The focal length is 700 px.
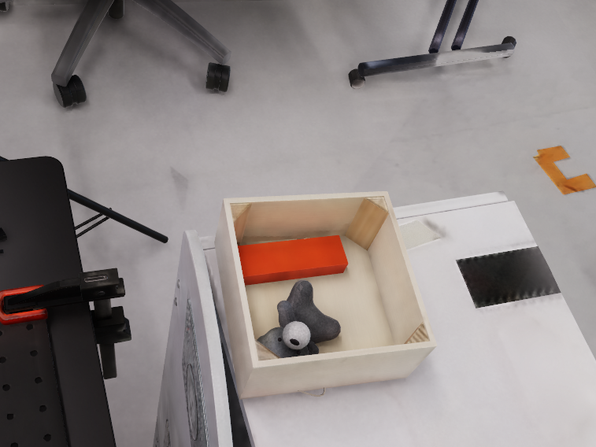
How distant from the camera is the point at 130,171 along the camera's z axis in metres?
1.579

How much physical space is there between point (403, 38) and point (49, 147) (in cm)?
104.0

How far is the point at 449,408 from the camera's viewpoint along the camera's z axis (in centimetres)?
52.5

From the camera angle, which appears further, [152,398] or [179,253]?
[179,253]

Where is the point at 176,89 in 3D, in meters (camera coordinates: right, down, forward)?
(-0.301, -0.334, 1.739)

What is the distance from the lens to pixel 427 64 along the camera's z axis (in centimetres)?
186.8

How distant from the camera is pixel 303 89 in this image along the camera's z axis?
182.9cm

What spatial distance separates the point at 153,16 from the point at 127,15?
67 millimetres

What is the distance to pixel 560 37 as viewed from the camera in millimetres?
2180

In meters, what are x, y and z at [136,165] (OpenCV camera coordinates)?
(-0.368, -0.132, 1.591)

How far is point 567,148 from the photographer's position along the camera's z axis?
191.6 cm

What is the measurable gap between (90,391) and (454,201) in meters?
0.364

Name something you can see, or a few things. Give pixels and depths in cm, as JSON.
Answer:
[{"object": "white flat panel", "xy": [194, 323], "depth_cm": 51.3}, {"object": "red block", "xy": [257, 264], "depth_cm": 53.4}]

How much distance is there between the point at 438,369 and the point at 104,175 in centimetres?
117.3

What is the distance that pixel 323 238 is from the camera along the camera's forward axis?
0.560 metres

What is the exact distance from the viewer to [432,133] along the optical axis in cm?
184.0

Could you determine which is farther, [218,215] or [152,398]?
[218,215]
